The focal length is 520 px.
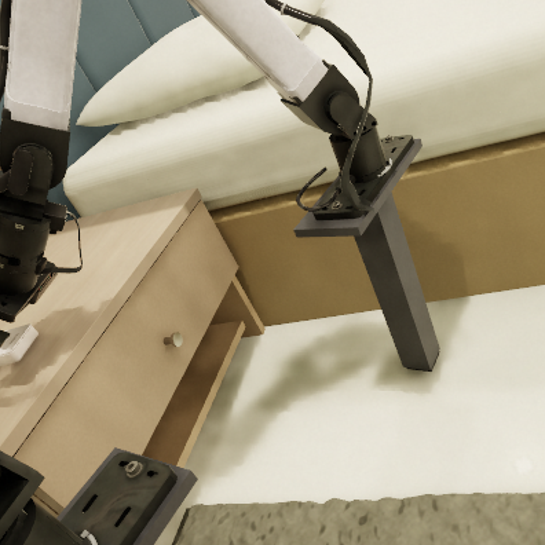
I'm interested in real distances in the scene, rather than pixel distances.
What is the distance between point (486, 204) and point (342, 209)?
0.333 m

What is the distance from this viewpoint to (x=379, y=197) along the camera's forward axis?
0.643 m

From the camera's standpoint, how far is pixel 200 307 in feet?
2.986

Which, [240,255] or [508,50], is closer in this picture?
[508,50]

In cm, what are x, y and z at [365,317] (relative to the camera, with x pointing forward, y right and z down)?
(103.2, 19.0, 9.0)

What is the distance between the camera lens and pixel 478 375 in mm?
799

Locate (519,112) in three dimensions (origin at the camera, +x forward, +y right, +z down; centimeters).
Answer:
(73.2, 36.2, -23.4)

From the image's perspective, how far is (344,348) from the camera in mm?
983

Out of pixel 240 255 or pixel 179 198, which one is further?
pixel 240 255

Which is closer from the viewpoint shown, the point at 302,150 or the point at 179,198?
the point at 302,150

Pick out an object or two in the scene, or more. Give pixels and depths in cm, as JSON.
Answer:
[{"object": "bedside drawer", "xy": [125, 377], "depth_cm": 73.1}, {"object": "pillow", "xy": [205, 58], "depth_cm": 101.8}]

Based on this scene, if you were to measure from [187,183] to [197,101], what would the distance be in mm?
232

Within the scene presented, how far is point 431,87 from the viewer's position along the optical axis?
2.460ft

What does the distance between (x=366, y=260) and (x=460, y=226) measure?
0.224 metres

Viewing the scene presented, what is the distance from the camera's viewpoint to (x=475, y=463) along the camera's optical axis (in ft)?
2.243

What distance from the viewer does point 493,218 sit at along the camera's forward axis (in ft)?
2.756

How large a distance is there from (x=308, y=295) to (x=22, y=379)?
54.9 cm

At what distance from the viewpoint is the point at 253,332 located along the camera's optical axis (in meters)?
1.130
